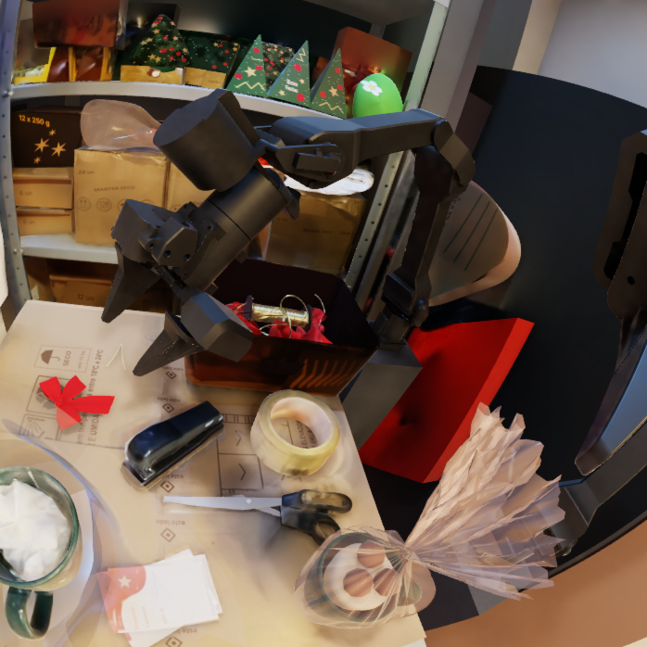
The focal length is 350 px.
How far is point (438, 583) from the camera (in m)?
0.393
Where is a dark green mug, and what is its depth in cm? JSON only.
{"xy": [16, 601], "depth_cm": 14.1}
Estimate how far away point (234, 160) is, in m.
0.229
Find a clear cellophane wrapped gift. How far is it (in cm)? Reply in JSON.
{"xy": [343, 590], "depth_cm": 21.8}
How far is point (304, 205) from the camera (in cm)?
78.8
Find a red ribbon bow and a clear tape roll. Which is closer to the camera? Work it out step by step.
Red ribbon bow: at (92, 402), depth ≈ 37.9 cm
Clear tape roll: at (320, 417), depth ≈ 45.0 cm
Comparison: 37.9 < 45.0
Closer to the camera: red ribbon bow
